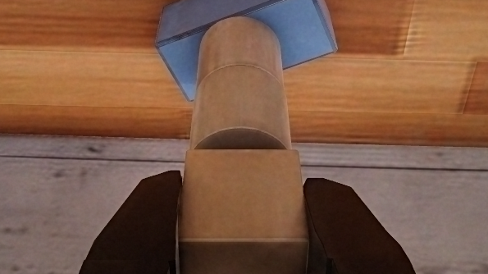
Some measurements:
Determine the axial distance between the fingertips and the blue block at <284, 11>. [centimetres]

7 centimetres

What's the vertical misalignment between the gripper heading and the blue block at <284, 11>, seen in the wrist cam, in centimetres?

up by 3 centimetres

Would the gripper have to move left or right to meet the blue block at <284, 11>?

right

